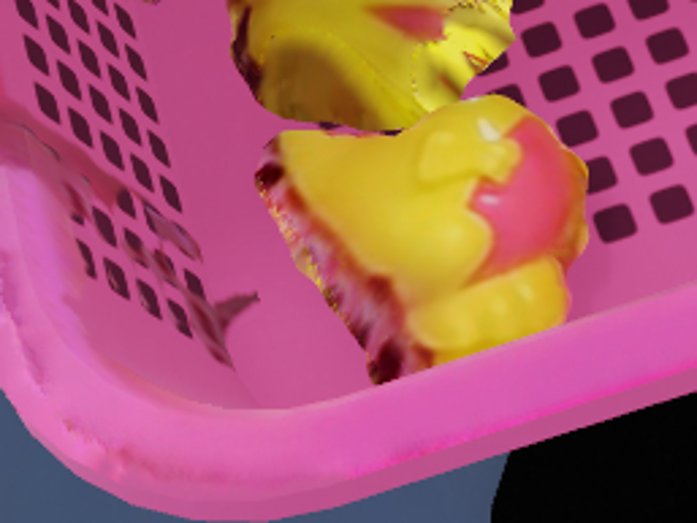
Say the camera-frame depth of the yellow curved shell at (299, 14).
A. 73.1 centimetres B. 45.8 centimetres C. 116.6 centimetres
B

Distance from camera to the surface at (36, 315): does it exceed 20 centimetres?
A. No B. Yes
B

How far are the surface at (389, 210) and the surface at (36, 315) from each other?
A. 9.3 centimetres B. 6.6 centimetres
A

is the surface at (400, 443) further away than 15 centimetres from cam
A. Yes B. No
A

